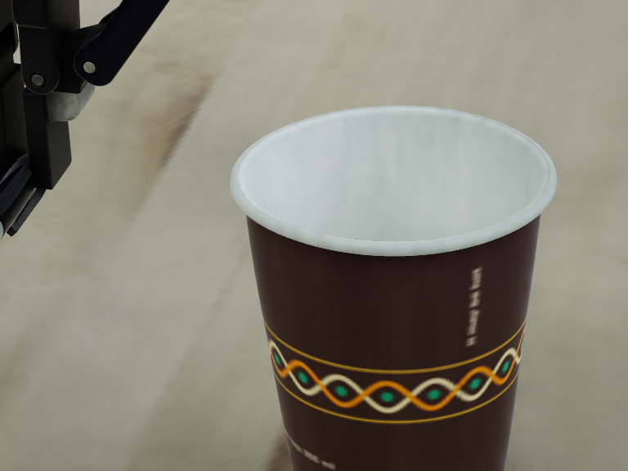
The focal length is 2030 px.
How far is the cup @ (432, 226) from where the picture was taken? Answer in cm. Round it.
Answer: 61
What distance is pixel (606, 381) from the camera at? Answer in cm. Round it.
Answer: 66
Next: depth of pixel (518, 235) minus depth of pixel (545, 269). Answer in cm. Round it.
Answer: -19
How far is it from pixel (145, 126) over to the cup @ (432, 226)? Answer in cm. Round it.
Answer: 27
